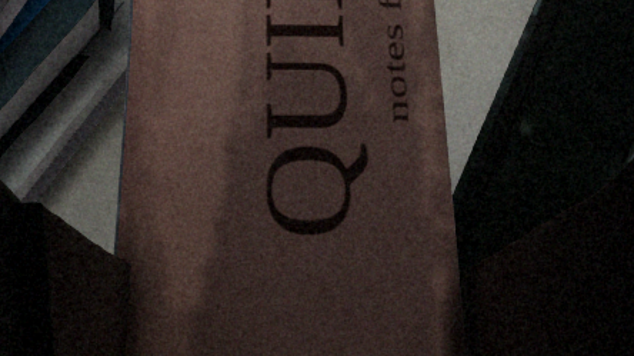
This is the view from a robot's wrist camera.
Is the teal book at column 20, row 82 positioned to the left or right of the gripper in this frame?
Left.
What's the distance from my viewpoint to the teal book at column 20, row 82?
255 millimetres.
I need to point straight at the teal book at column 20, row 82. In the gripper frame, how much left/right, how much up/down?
Left: 84 millimetres, down: 24 millimetres.
